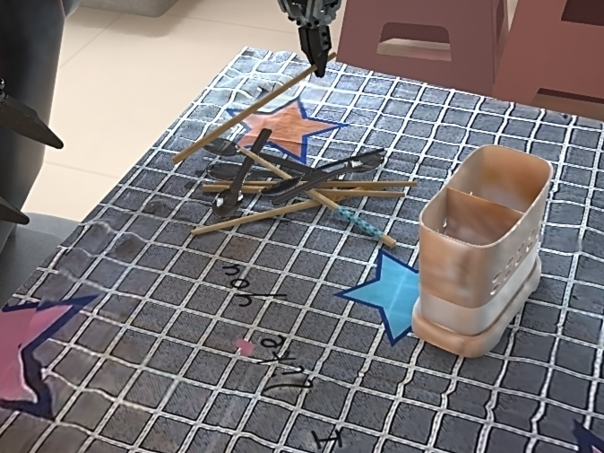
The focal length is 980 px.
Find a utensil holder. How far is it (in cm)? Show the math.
Location: (446, 311)
Edges: (466, 356), (492, 144)
Span in pixels = √((492 - 466)² + (356 - 144)²) = 214 px
Real span ≈ 21.5 cm
Distance = focal length × real span / span in pixels = 980 × 21.5 / 214 = 98.5 cm
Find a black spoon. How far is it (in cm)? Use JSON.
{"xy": [367, 164], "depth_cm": 121.3}
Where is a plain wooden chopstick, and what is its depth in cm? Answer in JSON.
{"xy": [193, 149], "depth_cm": 101.0}
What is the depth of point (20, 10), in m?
1.073
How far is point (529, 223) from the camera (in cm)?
93.1
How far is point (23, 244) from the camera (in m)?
1.453
